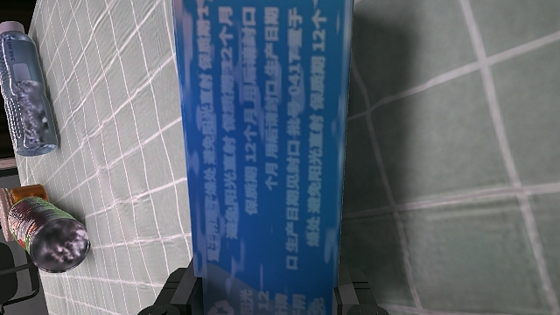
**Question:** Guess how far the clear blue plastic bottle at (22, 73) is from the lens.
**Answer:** 57.1 cm

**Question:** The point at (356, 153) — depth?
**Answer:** 17.3 cm

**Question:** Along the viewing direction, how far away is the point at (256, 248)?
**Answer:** 14.5 cm

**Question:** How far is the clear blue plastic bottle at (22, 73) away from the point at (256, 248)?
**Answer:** 55.0 cm

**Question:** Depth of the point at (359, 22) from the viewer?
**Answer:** 16.1 cm

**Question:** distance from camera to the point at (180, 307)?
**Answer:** 13.6 cm

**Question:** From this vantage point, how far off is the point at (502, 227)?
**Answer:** 13.2 cm

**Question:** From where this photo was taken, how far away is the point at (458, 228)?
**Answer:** 14.4 cm

